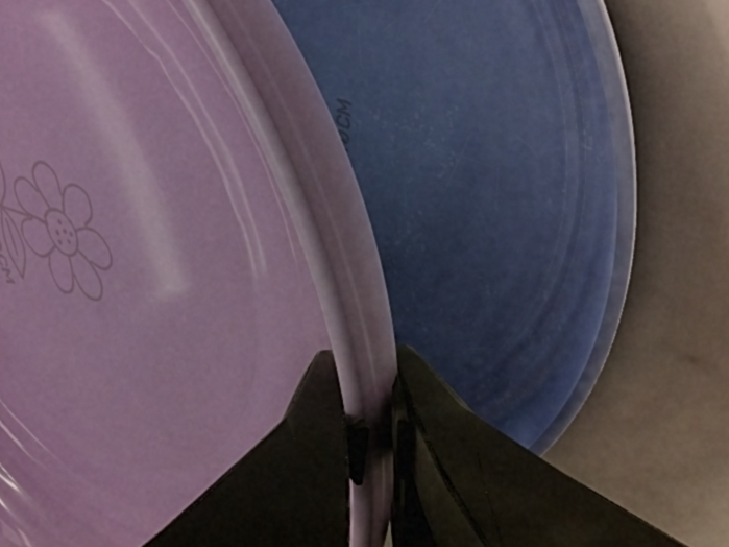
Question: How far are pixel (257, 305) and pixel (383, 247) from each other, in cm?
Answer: About 8.0 centimetres

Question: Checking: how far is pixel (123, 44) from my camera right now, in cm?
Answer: About 16.5 centimetres

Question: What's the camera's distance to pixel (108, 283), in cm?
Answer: About 19.8 centimetres

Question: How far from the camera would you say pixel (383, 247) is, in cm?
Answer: About 24.8 centimetres

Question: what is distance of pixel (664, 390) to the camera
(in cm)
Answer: About 22.9 centimetres

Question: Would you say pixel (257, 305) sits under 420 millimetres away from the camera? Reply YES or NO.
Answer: YES

